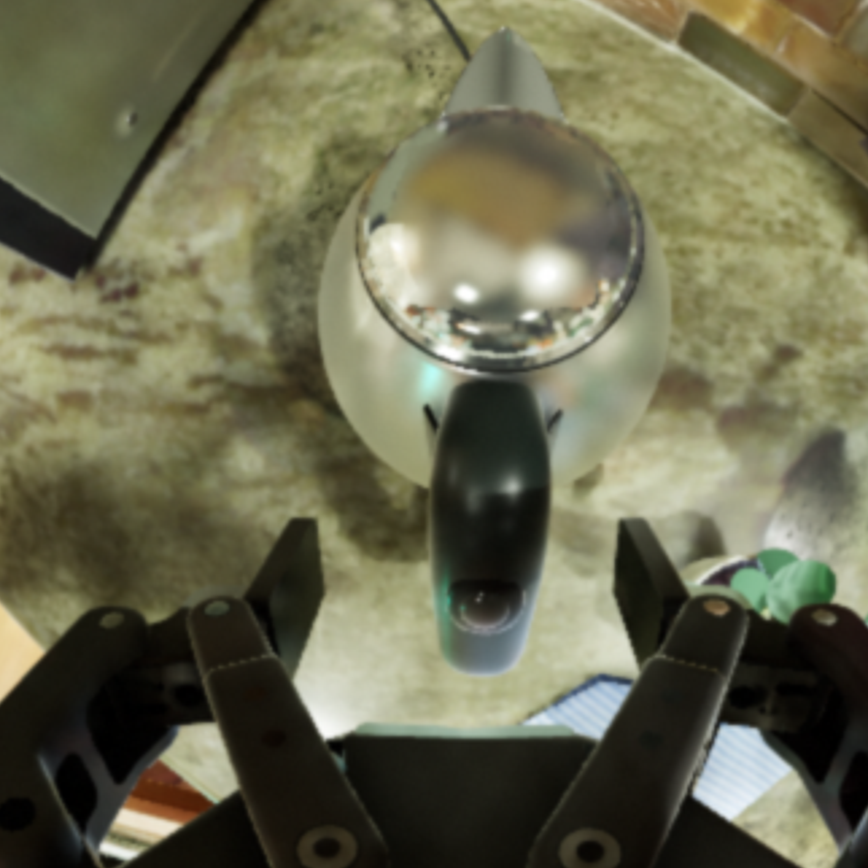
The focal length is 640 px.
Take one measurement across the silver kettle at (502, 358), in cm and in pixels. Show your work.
Actual size ≈ 12.2 cm
Endpoints: (324, 269), (633, 425)
Size in pixels = √((633 − 324)² + (425 − 269)²) = 346 px
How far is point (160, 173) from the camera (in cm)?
40.2
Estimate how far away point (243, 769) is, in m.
0.06
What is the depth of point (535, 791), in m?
0.07
